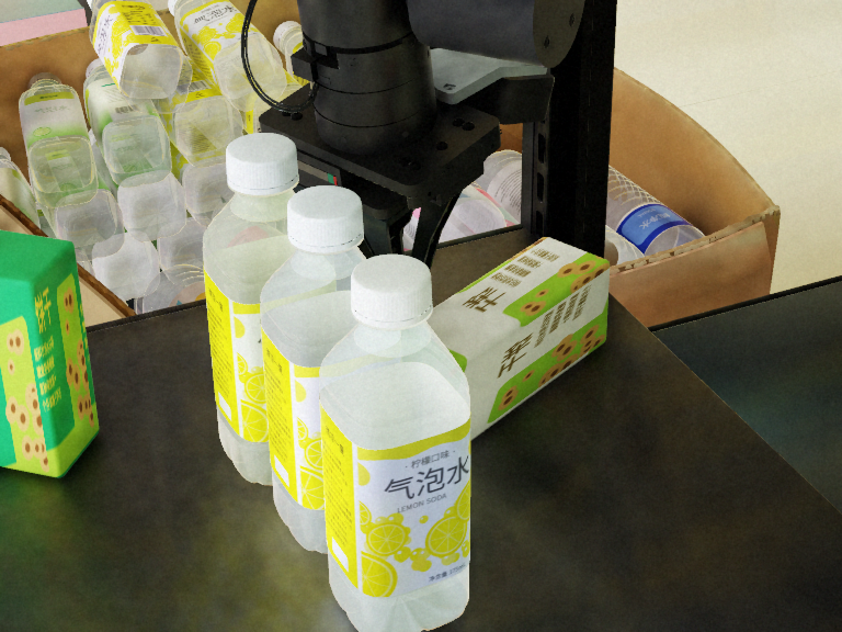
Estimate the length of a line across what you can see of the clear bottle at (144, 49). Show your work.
Physical size ≈ 6.3 cm
Opposite edges: (108, 71), (170, 34)
Apparent size = √((170 − 108)² + (71 − 34)²) = 72 px
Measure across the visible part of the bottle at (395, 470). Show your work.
Physical size ≈ 6.2 cm
Opposite edges: (323, 474), (470, 466)
Apparent size = √((470 − 323)² + (474 − 466)²) = 147 px
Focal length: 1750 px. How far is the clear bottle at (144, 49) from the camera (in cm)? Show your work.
Distance from the camera = focal length × physical size ÷ apparent size = 1750 × 6.3 ÷ 72 = 153.1 cm
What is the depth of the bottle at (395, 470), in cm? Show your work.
Distance from the camera = focal length × physical size ÷ apparent size = 1750 × 6.2 ÷ 147 = 73.8 cm
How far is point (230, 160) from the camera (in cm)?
76.4
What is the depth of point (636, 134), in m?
1.473
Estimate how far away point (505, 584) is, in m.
0.778
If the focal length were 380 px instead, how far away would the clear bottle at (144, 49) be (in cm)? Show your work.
Distance from the camera = focal length × physical size ÷ apparent size = 380 × 6.3 ÷ 72 = 33.2 cm
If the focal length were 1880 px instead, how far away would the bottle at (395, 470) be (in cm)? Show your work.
Distance from the camera = focal length × physical size ÷ apparent size = 1880 × 6.2 ÷ 147 = 79.3 cm
